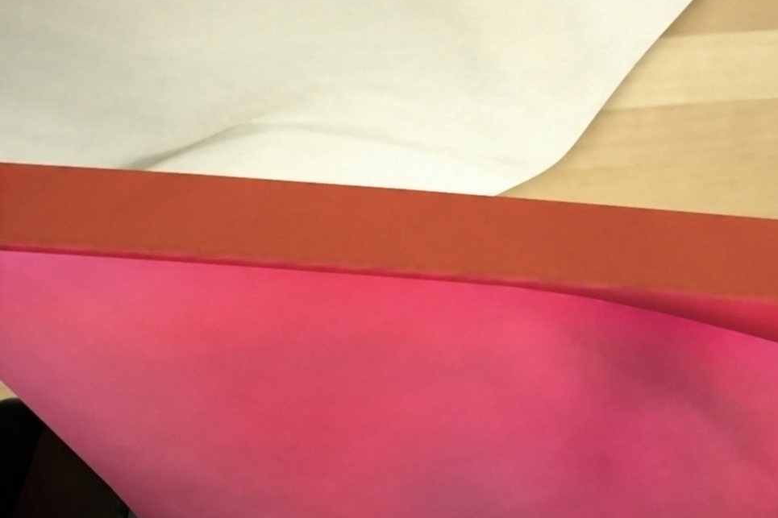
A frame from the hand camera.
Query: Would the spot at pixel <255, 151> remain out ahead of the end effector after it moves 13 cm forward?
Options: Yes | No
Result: Yes
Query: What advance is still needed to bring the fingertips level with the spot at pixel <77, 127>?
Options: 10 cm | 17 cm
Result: 10 cm
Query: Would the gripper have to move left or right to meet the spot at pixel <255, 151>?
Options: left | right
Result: left
